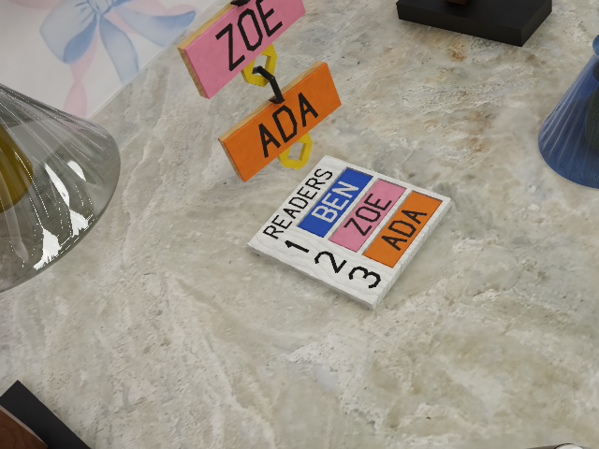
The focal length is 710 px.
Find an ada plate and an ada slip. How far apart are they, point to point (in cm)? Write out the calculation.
Ada plate: at (281, 120), depth: about 43.6 cm
Ada slip: at (390, 250), depth: about 46.1 cm
Difference across the image: about 10.8 cm
Depth difference = 46.1 - 43.6 = 2.5 cm
Distance = sqrt(difference across the image^2 + depth difference^2) = sqrt(10.8^2 + 2.5^2) = 11.1 cm
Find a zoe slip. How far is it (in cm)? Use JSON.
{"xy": [376, 211], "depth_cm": 48.5}
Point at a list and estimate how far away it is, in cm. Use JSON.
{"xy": [372, 280], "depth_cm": 44.9}
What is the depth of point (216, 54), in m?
0.379
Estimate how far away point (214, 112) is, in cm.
61.8
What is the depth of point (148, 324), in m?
0.484
